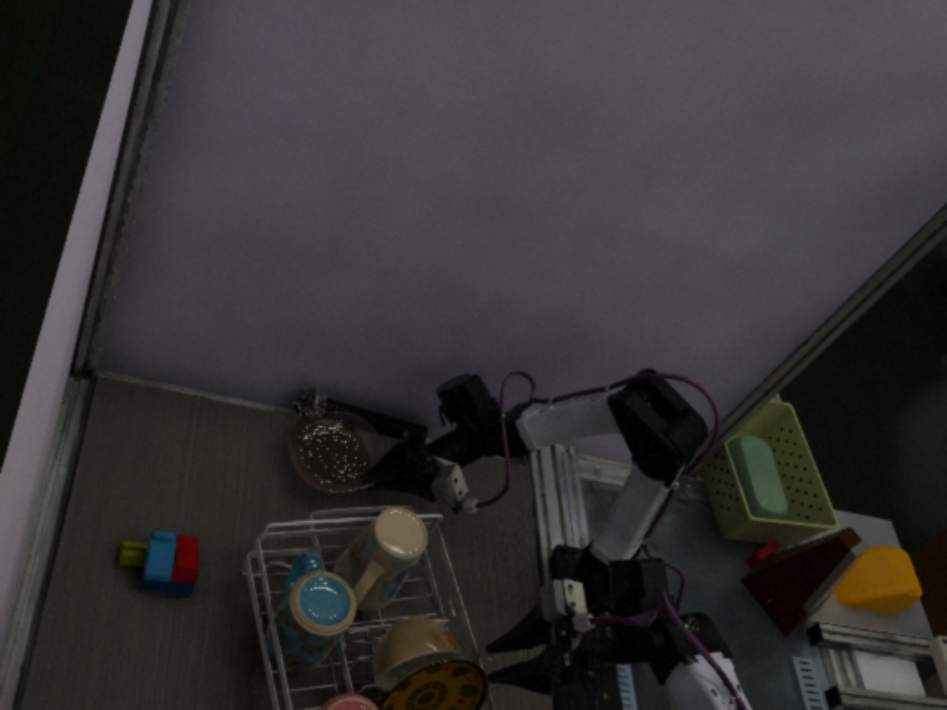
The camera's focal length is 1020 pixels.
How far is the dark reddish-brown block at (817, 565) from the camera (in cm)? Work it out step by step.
Physical size: about 21.0 cm
Opposite edges: (762, 609), (857, 534)
Size in the image = sqrt((857 - 762)^2 + (609 - 534)^2) = 121 px
Distance from the camera = focal length * physical size / size in the image = 1020 * 21.0 / 121 = 177.0 cm
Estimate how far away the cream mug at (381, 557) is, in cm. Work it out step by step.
Physical size: about 8.2 cm
Opposite edges: (358, 536), (405, 578)
Size in the image = sqrt((405 - 358)^2 + (578 - 536)^2) = 63 px
Distance from the camera = focal length * physical size / size in the image = 1020 * 8.2 / 63 = 132.8 cm
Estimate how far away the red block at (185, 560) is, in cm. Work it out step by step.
Physical size: about 6.3 cm
Opposite edges: (183, 582), (189, 537)
Size in the image = sqrt((189 - 183)^2 + (582 - 537)^2) = 45 px
Distance from the camera = focal length * physical size / size in the image = 1020 * 6.3 / 45 = 142.8 cm
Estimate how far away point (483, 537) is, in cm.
159.3
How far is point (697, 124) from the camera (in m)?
1.260
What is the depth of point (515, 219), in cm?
136.4
